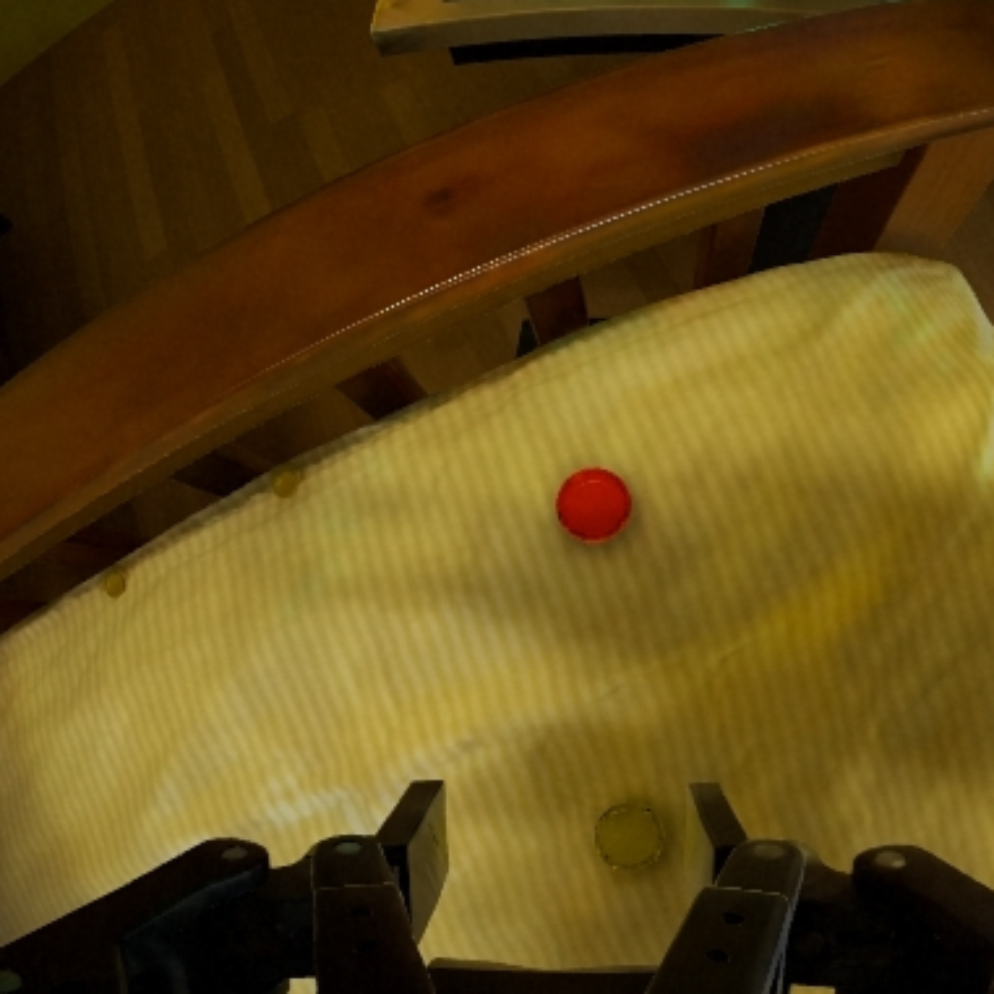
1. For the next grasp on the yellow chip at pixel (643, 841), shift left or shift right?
Right.
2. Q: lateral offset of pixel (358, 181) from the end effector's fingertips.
8.1 cm left.
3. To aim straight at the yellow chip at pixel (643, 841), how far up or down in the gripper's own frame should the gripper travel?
7.6 cm down.
